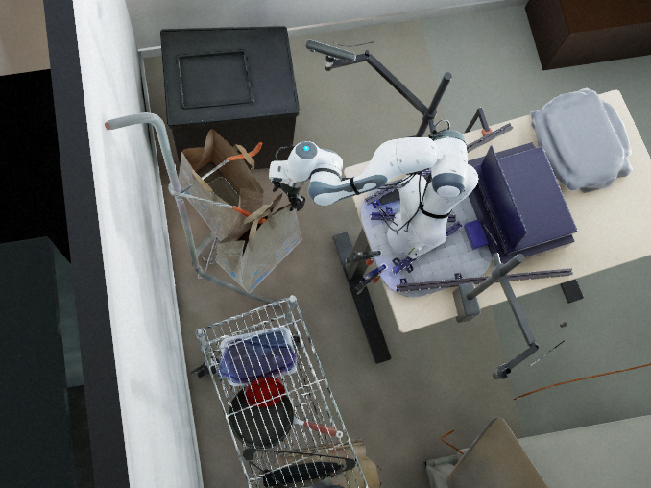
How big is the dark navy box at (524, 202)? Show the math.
Physical size ≈ 36.0 cm
Edge pixels: (506, 156), (541, 243)
Size in the image = √((541 - 506)² + (243 - 156)²) = 94 px
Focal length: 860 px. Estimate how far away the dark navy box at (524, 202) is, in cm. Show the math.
Distance from the camera = focal length · physical size / size in the image = 860 · 36.0 / 94 = 329.4 cm
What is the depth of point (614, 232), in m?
3.38
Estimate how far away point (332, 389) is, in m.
4.19
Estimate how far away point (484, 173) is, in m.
3.27
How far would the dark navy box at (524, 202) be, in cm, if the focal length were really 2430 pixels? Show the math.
Distance from the camera = focal length · physical size / size in the image = 2430 · 36.0 / 94 = 930.6 cm
